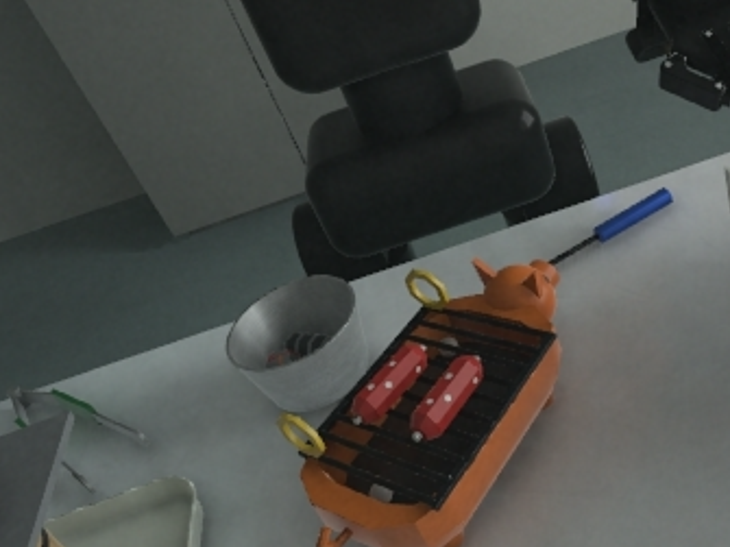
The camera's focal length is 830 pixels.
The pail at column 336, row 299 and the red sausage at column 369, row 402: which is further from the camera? pail
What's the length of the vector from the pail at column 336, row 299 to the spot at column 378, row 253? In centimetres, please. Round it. 24
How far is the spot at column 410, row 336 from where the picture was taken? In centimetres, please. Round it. 62
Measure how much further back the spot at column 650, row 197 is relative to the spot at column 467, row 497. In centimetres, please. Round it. 21
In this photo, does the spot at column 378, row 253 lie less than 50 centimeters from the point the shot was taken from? no
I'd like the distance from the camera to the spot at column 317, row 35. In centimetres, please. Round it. 80
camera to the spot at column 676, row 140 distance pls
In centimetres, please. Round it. 211
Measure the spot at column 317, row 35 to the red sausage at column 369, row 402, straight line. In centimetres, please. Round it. 39
